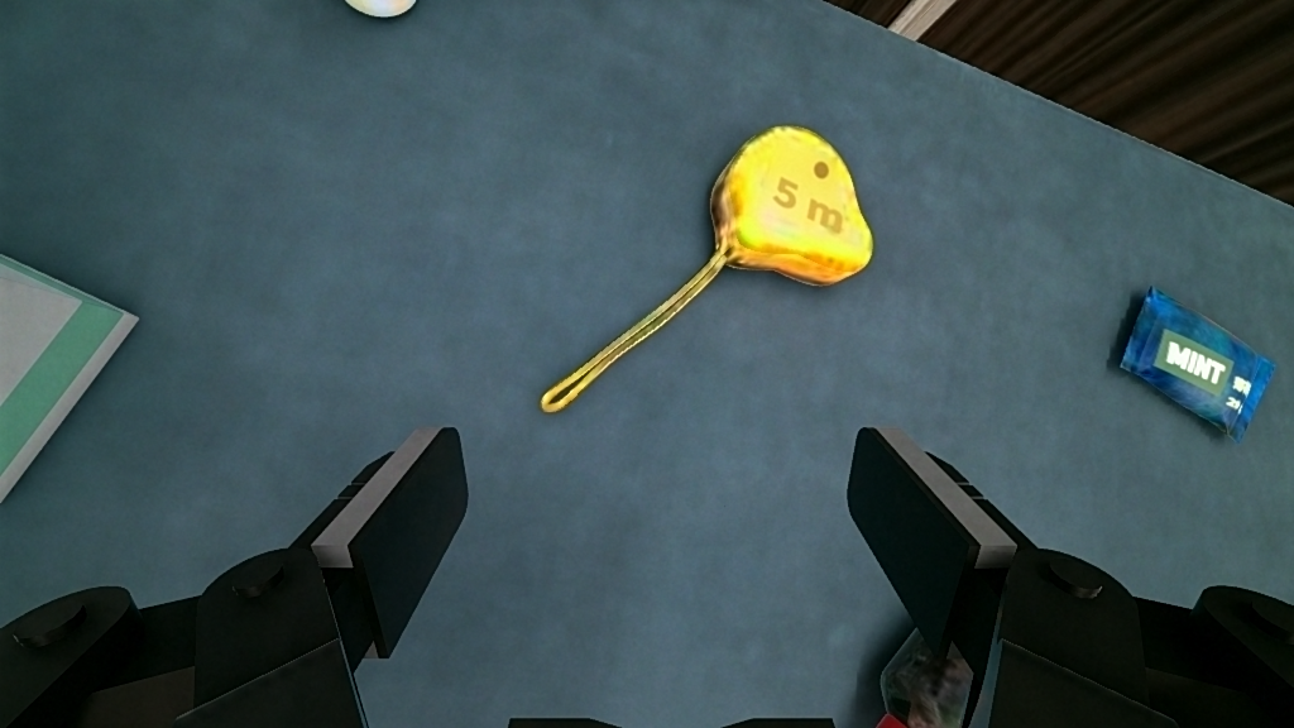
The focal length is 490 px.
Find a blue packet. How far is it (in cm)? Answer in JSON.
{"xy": [1230, 397], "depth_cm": 30.8}
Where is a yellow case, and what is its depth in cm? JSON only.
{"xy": [781, 201], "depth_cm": 23.6}
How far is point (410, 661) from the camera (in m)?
0.199
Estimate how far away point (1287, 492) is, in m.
0.336
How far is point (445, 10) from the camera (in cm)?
23.9
